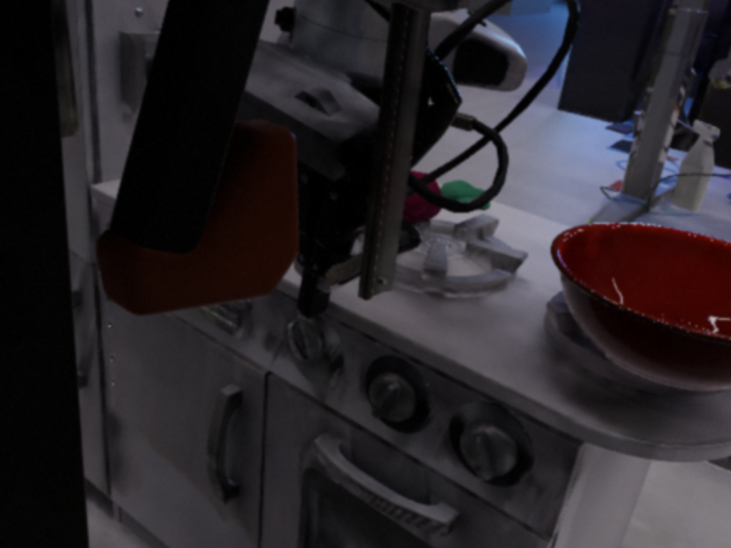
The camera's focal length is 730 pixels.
| distance camera to the red bowl at (623, 296) | 50.0 cm |
| depth order the toy oven knob at (307, 334) vs the spot at pixel (621, 347) - farther | The toy oven knob at (307, 334) |
| the spot at pixel (647, 234) depth (from camera) | 50.4 cm |
| distance from the toy oven knob at (307, 334) to the red bowl at (623, 296) | 22.2 cm |
| deeper of the spot at pixel (220, 107) and the spot at pixel (303, 250) | The spot at pixel (303, 250) |
| distant one of the spot at pixel (151, 190), the spot at pixel (427, 430) | The spot at pixel (427, 430) |
| the spot at pixel (341, 89) camera distance | 34.8 cm |
